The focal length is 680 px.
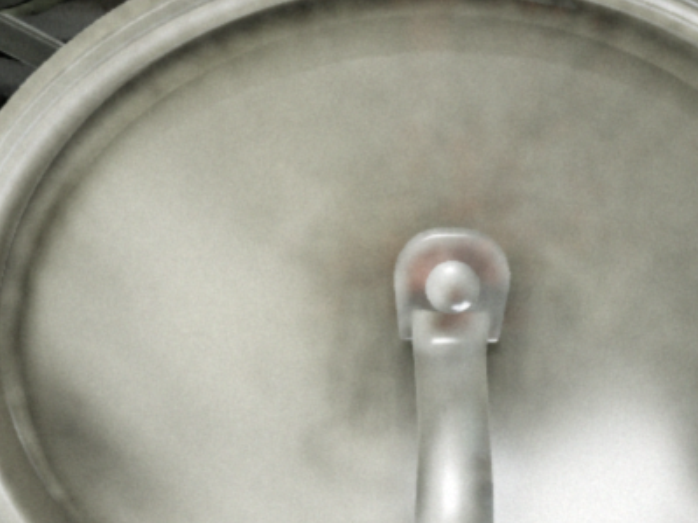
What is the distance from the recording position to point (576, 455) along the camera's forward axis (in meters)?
0.125

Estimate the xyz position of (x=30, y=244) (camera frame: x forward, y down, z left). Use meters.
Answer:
(0.129, -0.003, 0.057)

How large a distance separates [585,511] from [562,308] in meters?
0.049

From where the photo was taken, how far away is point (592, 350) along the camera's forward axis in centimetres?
11.6

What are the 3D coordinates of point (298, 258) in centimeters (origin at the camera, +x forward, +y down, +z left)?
(11.4, 0.0, 0.8)

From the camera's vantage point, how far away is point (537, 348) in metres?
0.115

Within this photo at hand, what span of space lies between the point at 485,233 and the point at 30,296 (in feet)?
0.283

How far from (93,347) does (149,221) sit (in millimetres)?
30

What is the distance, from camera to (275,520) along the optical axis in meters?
0.139

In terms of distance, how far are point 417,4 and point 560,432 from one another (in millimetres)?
79

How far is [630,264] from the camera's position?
11.1 cm

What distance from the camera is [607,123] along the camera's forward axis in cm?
10.7

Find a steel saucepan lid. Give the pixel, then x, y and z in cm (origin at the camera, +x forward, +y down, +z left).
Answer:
(474, 383), at (10.3, 1.9, -2.0)

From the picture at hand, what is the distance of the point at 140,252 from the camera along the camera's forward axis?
12.2cm

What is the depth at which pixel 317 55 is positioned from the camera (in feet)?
0.354
